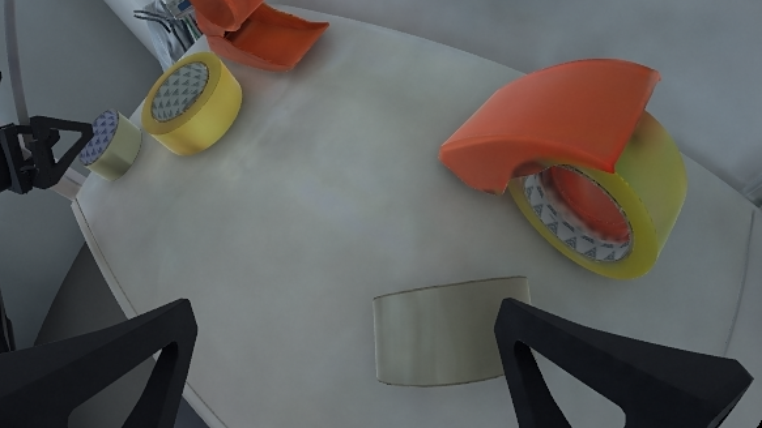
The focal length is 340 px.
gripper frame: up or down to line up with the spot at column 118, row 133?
Up.
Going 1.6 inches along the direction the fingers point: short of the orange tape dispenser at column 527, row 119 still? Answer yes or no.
Yes.
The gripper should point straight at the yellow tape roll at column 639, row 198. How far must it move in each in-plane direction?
Right 4.9 inches / up 1.2 inches.
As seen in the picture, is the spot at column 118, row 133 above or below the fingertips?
Above.
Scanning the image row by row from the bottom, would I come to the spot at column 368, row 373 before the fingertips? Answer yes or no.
Yes.
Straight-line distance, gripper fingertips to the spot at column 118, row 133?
~14.6 inches.
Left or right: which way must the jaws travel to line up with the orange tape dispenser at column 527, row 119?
Right.
